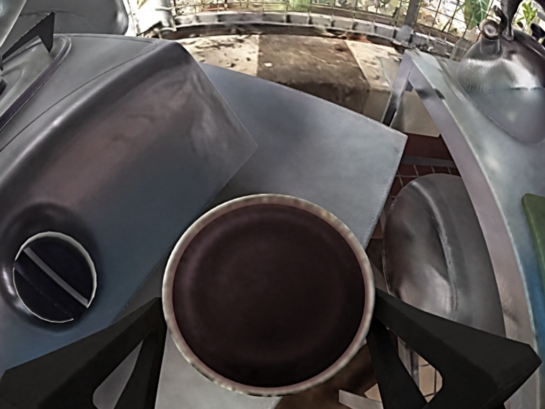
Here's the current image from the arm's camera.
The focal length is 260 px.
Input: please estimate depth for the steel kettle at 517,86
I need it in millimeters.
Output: Its depth is about 207 mm.
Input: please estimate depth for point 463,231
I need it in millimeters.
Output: Its depth is about 306 mm.
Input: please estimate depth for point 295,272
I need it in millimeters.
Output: Its depth is about 91 mm.
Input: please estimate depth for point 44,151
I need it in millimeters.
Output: Its depth is about 90 mm.
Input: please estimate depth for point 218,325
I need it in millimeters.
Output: Its depth is about 81 mm.
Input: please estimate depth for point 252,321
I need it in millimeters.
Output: Its depth is about 81 mm.
